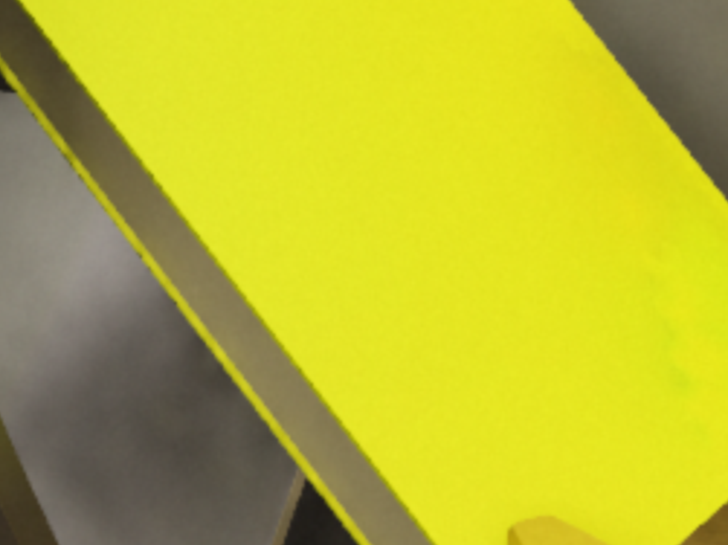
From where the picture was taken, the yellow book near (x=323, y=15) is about 61.4 cm away.
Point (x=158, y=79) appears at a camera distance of 58.1 cm.
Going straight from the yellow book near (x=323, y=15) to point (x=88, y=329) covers 28.7 cm.
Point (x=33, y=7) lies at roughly 57.5 cm from the camera.
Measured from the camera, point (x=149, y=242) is 59.3 cm away.
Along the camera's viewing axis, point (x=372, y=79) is 61.1 cm out.
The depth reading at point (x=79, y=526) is 78.7 cm.
